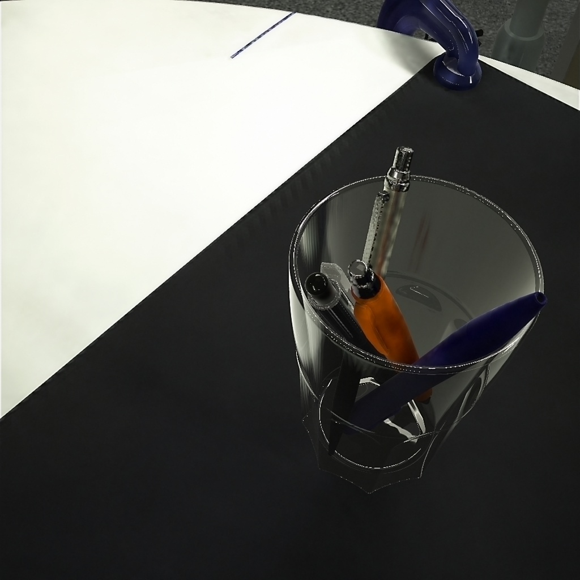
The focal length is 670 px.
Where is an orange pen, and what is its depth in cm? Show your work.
Location: (389, 341)
Edge pixels: (359, 325), (397, 304)
Size in pixels = √((397 - 359)² + (325 - 304)²) = 43 px
Real size ≈ 1.3 cm
Depth = focal length · real size / size in pixels = 670 · 1.3 / 43 = 20.3 cm
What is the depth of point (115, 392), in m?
0.32
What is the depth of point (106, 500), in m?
0.29
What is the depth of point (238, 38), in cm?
46.0
